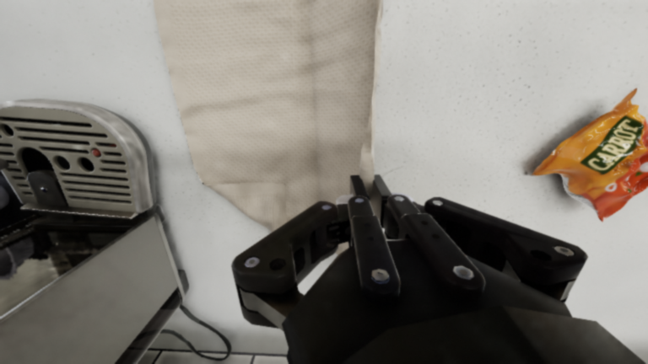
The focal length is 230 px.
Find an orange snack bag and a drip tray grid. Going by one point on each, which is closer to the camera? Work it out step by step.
Orange snack bag: at (613, 146), depth ≈ 24.5 cm
Drip tray grid: at (77, 166), depth ≈ 29.2 cm
Comparison: 24.5 < 29.2
Answer: orange snack bag
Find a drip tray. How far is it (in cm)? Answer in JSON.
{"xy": [146, 180], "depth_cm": 31.2}
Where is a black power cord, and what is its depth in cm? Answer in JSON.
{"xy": [228, 345], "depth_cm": 45.1}
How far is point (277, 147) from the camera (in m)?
0.31
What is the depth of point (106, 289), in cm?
26.9
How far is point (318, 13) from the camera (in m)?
0.24
